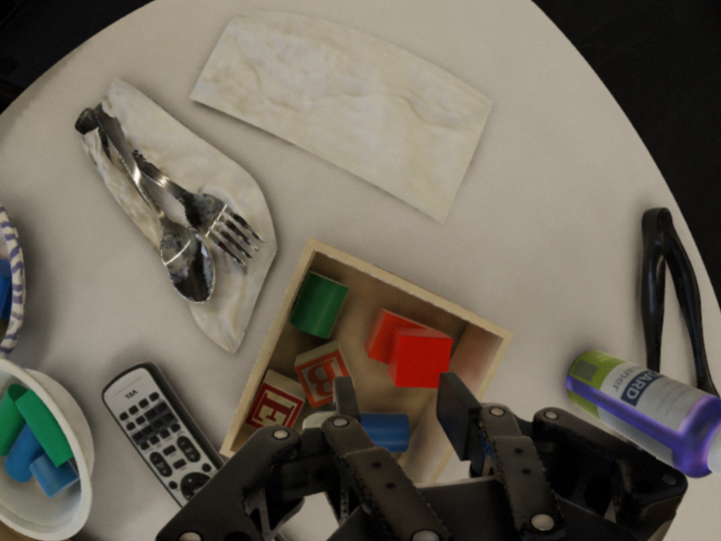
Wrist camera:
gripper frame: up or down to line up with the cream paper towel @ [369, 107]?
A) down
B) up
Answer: B
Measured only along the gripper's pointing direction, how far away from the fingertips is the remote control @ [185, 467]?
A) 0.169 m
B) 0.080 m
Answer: B
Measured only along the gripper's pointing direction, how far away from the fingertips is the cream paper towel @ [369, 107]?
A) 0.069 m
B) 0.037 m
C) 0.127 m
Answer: C
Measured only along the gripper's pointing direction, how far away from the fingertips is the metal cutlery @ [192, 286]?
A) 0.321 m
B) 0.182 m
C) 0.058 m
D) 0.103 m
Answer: D
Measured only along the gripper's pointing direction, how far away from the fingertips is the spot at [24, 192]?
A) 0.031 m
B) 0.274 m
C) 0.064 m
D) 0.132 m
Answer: D
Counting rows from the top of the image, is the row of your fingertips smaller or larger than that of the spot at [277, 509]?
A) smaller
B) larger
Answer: A
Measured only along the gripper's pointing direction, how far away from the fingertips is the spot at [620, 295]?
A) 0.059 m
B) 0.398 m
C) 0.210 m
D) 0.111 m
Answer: D
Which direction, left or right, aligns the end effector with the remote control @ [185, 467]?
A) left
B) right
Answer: A
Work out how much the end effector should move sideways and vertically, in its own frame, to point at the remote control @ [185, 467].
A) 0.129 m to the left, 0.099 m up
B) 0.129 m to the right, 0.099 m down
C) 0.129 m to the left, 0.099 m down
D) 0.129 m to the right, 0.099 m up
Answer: C
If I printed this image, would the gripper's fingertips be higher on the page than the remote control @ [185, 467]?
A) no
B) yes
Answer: B
